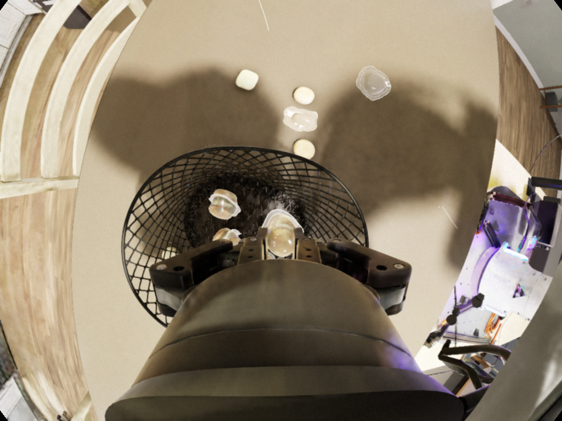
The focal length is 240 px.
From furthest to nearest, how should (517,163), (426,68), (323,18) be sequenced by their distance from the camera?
(517,163) → (426,68) → (323,18)

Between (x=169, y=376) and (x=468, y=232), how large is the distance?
0.491 meters

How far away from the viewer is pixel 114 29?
2.655 ft

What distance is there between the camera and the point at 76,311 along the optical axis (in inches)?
9.98

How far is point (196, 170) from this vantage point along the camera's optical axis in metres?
0.257

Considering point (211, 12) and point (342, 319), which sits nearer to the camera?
point (342, 319)

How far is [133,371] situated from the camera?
28.5 centimetres

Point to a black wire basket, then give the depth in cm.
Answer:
[123, 250], 15.3 cm

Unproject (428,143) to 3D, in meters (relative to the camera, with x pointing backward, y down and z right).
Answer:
(-0.302, -0.101, 0.222)

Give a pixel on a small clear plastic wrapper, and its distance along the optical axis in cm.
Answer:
[372,88], 25.9 cm

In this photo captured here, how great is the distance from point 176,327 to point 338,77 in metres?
0.311

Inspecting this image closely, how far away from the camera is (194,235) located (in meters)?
0.266

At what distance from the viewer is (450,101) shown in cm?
29.8

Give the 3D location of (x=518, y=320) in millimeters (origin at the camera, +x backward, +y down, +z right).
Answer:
(-636, 530, 1137)

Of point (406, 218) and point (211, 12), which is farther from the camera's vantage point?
point (406, 218)

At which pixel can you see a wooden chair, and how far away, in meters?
(51, 117), 0.273 meters

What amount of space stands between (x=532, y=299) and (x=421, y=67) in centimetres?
51.1

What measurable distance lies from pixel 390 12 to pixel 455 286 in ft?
1.849

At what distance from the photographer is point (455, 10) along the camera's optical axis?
10.69 inches

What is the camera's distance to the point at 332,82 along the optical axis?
265mm
